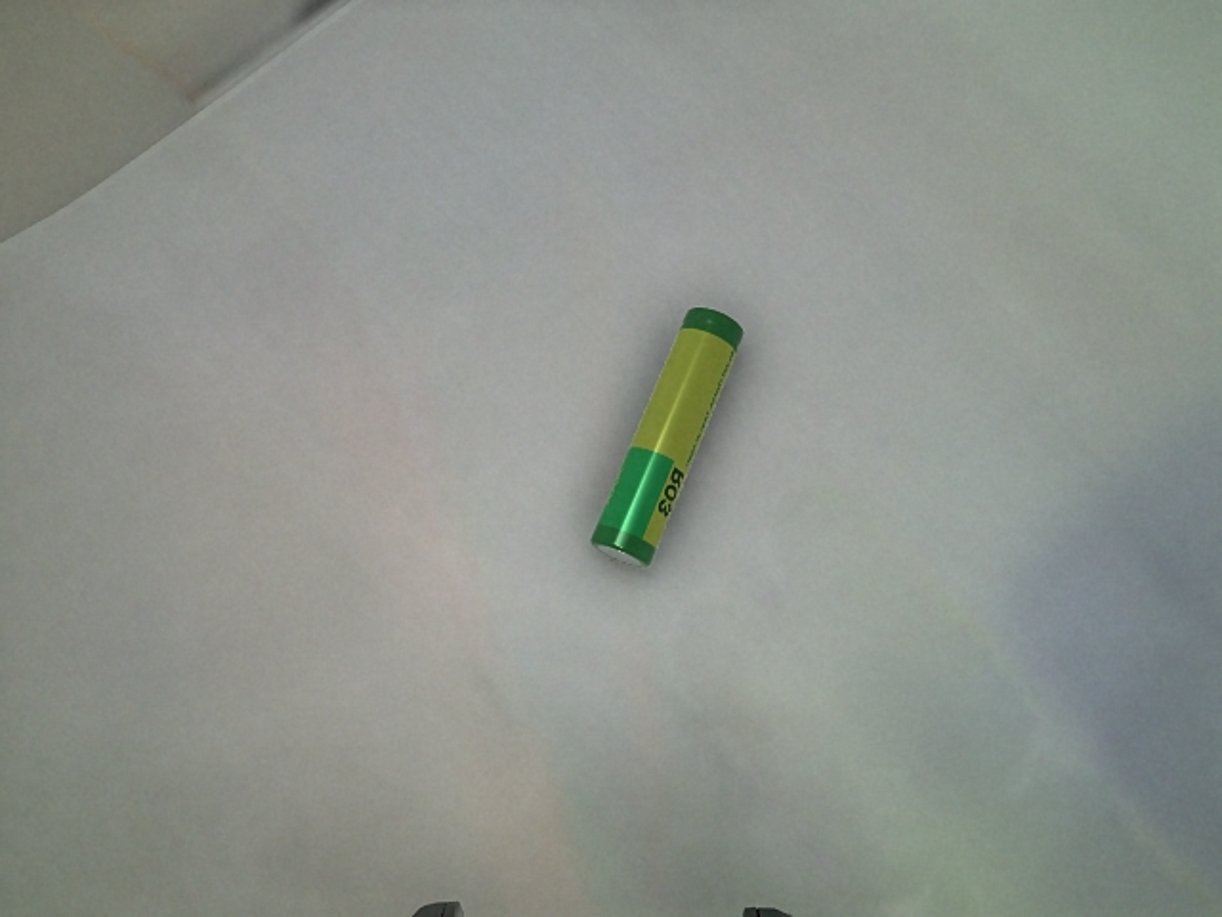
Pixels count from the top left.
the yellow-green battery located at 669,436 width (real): 1.0cm
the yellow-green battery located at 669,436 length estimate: 4.3cm
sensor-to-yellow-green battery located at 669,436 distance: 18.0cm
